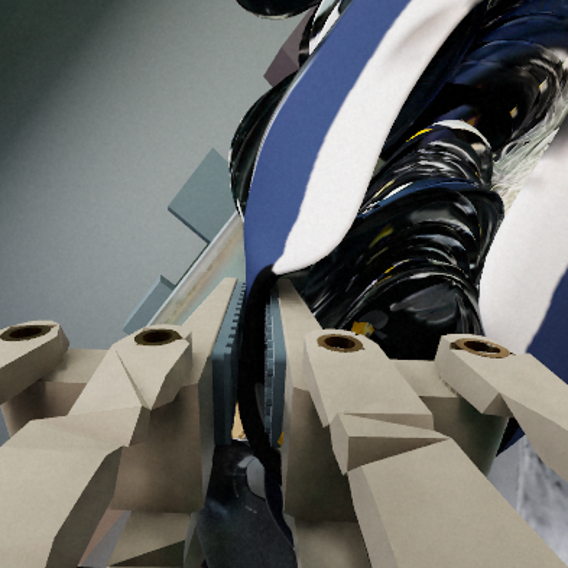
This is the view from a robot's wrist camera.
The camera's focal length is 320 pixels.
### Tell me if pixel (463, 279) is beyond 20 cm from the camera.
a. Yes
b. No
a

### What depth does the camera see pixel (549, 496) at?
a. 44 cm
b. 21 cm
b

### Depth reading at pixel (510, 295)?
a. 4 cm
b. 6 cm
b

### Find the distance between pixel (242, 399) and the camera.
a. 14 cm
b. 7 cm
b

